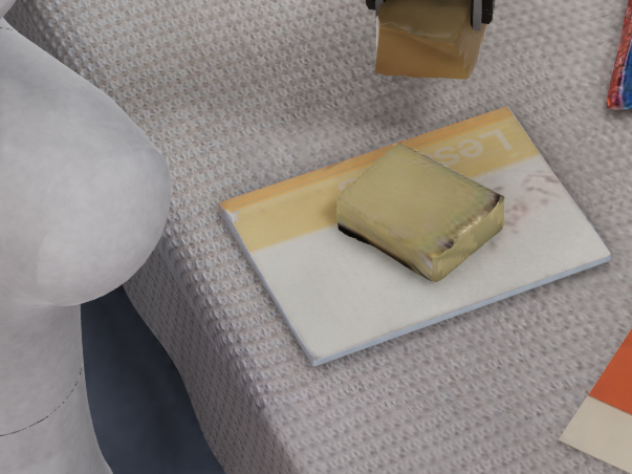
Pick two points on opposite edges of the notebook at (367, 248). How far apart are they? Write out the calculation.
Real span ≈ 21.1 cm
Endpoints: (264, 285), (558, 180)
Span in the image = √((558 - 264)² + (285 - 180)²) = 312 px
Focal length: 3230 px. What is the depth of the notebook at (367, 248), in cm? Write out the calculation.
Distance from the camera = focal length × real span / span in the image = 3230 × 21.1 / 312 = 218.4 cm
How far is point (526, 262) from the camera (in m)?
2.07
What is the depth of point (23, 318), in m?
1.69
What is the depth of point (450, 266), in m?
2.06
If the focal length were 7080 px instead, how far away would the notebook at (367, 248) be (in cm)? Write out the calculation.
Distance from the camera = focal length × real span / span in the image = 7080 × 21.1 / 312 = 478.8 cm
